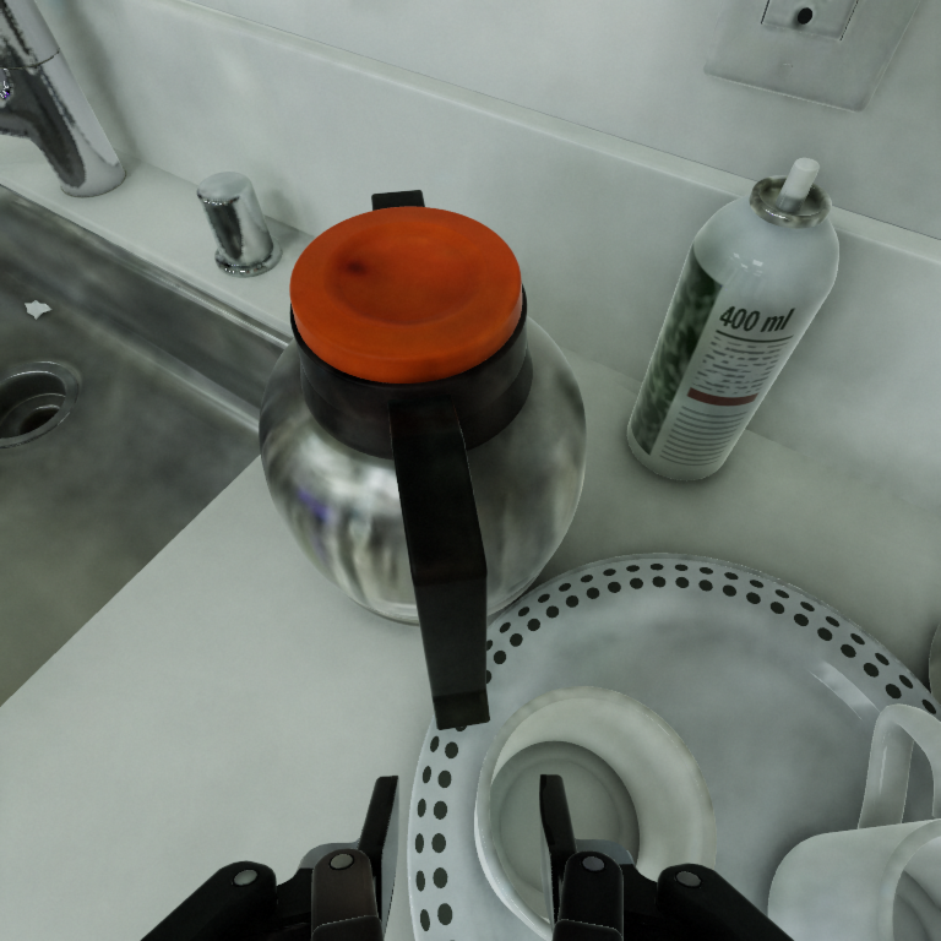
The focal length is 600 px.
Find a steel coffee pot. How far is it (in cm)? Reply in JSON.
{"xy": [390, 484], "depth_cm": 23.7}
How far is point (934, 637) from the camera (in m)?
0.326
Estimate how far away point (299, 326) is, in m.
0.218
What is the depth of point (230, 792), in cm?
29.3
